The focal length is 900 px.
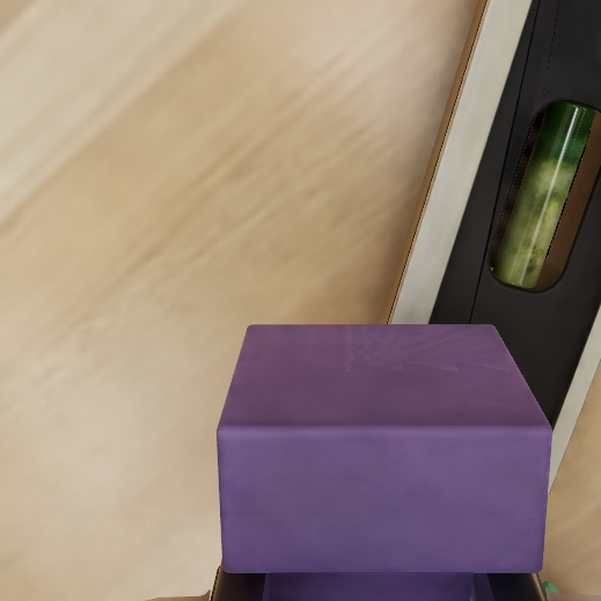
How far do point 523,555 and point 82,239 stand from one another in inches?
4.81

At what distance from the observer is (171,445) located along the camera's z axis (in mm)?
203

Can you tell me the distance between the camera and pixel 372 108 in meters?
0.182

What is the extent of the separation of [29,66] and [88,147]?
0.019 m

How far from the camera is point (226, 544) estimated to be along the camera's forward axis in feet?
0.336

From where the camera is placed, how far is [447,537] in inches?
3.99

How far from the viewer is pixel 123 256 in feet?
0.630

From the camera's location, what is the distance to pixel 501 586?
4.37 inches

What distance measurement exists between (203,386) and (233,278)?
26 millimetres

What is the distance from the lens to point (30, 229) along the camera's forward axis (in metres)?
0.191

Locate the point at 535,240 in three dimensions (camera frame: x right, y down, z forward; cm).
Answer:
(4.5, -1.2, 17.3)

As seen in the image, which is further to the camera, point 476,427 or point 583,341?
point 583,341

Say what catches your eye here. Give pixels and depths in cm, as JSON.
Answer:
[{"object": "black torpedo level", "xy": [580, 41], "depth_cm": 16.2}]

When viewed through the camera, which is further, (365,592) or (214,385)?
(214,385)

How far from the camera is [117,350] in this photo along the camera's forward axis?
197mm

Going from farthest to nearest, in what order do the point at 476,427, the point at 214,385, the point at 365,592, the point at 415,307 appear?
the point at 214,385
the point at 415,307
the point at 365,592
the point at 476,427

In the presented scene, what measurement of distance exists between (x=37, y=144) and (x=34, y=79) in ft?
0.042

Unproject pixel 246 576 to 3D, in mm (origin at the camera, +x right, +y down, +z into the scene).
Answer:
(-7, 35, 114)
